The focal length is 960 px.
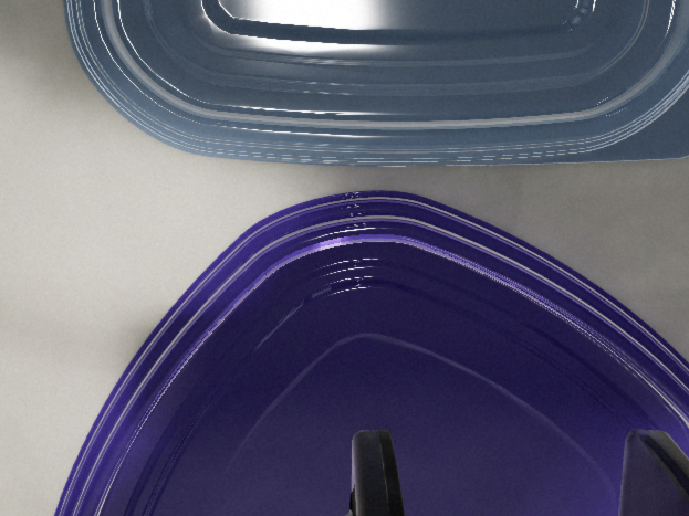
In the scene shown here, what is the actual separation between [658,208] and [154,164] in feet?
0.424

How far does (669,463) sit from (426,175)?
0.111 meters

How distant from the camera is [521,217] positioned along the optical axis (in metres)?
0.246

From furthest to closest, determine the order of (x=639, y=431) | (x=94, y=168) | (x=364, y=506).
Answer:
(x=94, y=168) > (x=639, y=431) > (x=364, y=506)

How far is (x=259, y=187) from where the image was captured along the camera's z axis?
24.0 cm

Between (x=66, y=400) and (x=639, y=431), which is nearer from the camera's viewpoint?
(x=639, y=431)

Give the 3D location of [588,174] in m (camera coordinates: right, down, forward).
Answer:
(0.062, -0.021, 0.244)

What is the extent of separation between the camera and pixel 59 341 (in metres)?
0.248

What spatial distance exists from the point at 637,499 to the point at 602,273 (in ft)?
0.328

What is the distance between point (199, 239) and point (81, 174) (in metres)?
0.033

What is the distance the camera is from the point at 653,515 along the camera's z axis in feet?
0.499

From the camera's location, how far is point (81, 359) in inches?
9.82

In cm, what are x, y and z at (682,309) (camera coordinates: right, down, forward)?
(9.0, 1.4, 25.4)

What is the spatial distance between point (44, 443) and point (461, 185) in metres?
0.130

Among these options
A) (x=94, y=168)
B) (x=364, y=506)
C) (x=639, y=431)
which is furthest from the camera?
(x=94, y=168)

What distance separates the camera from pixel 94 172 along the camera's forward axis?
9.34 inches

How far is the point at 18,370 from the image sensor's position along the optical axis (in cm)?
24.9

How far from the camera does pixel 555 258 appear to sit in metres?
0.249

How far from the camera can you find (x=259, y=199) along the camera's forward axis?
241mm

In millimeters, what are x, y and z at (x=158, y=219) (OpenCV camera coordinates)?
(-47, -10, 241)

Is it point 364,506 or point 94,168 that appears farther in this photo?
point 94,168

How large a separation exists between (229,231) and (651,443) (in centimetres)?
12.3

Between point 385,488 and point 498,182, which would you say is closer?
point 385,488
